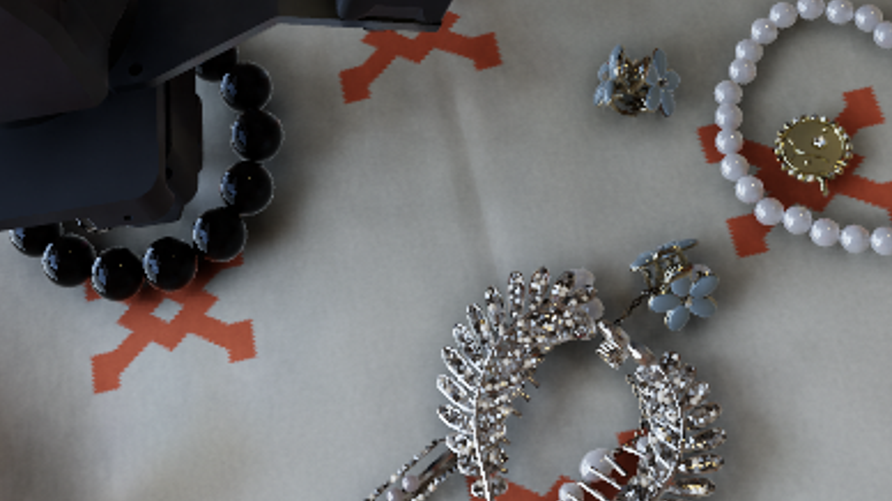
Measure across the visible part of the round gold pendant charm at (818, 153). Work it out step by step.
True size: about 1.9 cm
Endpoints: (784, 127), (843, 172)
Size in the image = sqrt((843 - 784)^2 + (172 - 127)^2) = 74 px
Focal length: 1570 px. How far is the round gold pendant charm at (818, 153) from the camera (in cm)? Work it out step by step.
Depth = focal length * true size / size in the image = 1570 * 1.9 / 74 = 40.3 cm
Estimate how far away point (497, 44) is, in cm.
46.2
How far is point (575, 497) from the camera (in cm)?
38.6
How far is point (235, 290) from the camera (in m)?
0.445
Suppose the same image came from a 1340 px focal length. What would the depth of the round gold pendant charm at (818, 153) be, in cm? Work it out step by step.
Depth = focal length * true size / size in the image = 1340 * 1.9 / 74 = 34.4 cm
